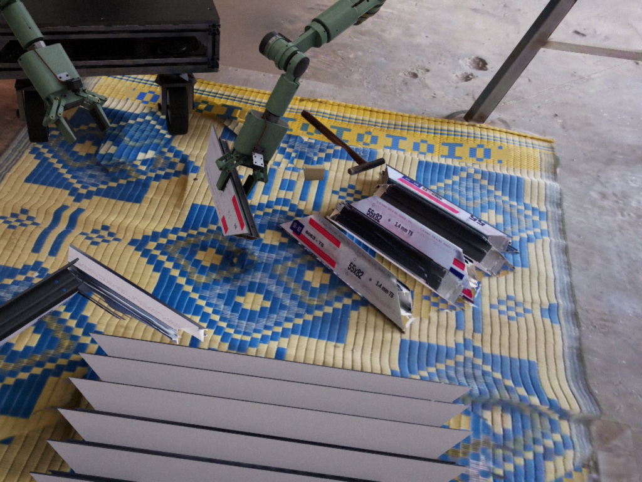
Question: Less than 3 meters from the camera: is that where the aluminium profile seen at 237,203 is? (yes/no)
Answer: yes

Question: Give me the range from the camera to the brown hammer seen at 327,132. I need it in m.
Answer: 2.24

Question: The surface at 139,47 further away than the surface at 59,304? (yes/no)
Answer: yes

